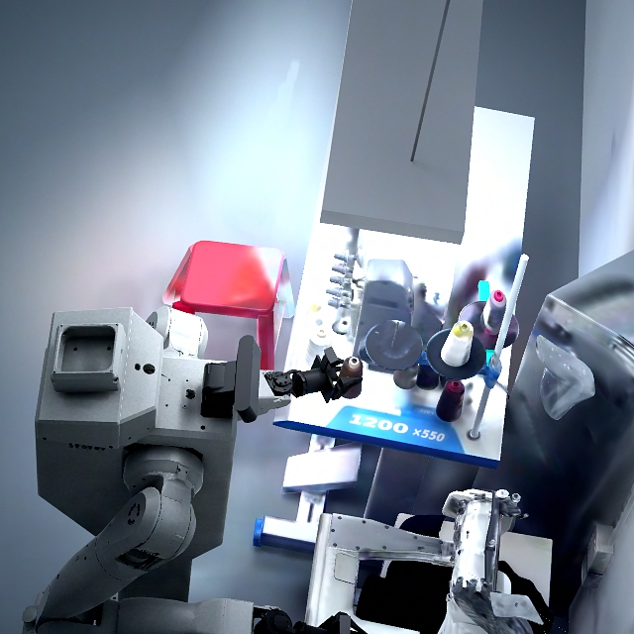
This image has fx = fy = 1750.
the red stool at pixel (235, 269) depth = 16.8 ft
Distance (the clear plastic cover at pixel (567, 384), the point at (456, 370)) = 1.0 ft
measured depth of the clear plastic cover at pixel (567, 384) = 13.8 ft
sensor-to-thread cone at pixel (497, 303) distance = 13.5 ft
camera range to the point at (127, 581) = 11.2 ft
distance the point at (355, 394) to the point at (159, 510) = 3.7 ft
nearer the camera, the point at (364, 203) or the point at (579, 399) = the point at (364, 203)
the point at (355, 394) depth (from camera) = 14.2 ft
